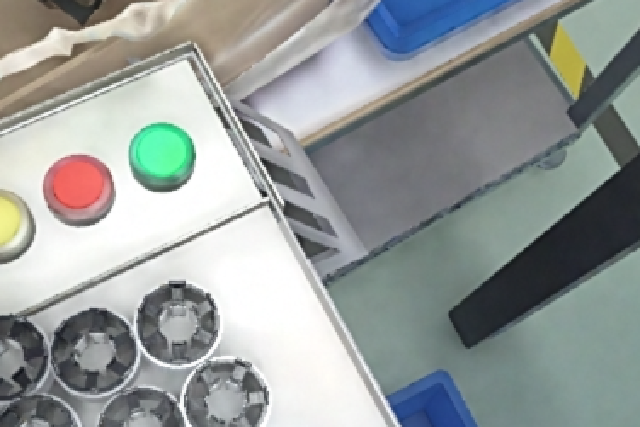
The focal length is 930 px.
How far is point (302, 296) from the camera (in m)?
0.41
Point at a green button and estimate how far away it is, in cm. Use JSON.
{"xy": [172, 153], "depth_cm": 40.5}
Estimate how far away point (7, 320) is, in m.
0.37
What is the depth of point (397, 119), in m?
1.19
